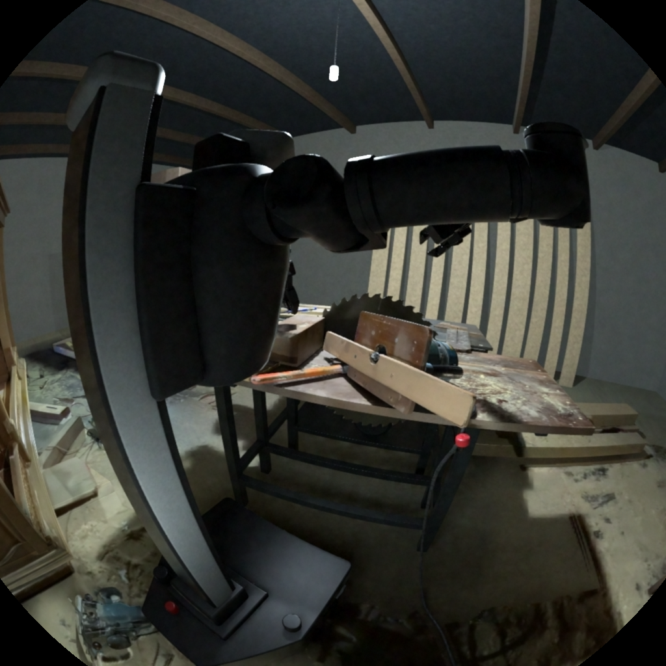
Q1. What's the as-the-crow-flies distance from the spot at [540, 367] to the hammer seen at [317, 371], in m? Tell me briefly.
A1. roughly 0.860 meters

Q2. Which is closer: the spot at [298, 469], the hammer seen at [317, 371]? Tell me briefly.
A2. The hammer seen at [317, 371] sits closer.

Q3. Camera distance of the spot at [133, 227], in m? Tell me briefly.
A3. I'd say 0.259 meters.

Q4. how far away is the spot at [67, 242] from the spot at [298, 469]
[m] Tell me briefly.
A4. The distance is about 1.604 meters.

